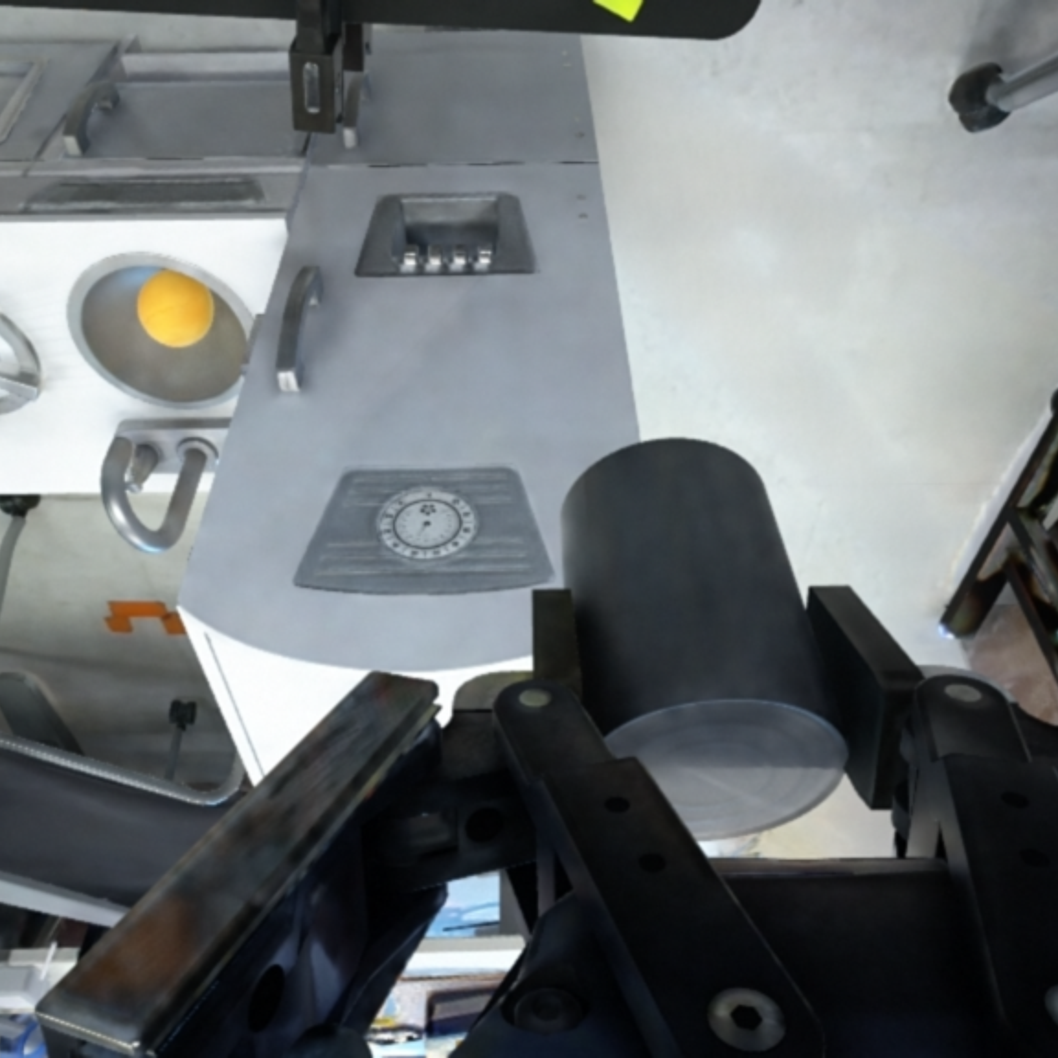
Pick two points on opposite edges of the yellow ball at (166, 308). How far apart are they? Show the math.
Actual size ≈ 6.3 cm
Edges: (137, 308), (213, 308)
Size in the image = 213 - 137 = 76 px
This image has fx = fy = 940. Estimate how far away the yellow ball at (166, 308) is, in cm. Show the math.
Depth = focal length × actual size / size in the image = 940 × 6.3 / 76 = 77.9 cm
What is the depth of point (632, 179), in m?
1.196
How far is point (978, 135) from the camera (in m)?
1.158
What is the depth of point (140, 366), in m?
0.879
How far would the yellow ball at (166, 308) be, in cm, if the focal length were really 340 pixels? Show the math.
Depth = focal length × actual size / size in the image = 340 × 6.3 / 76 = 28.2 cm
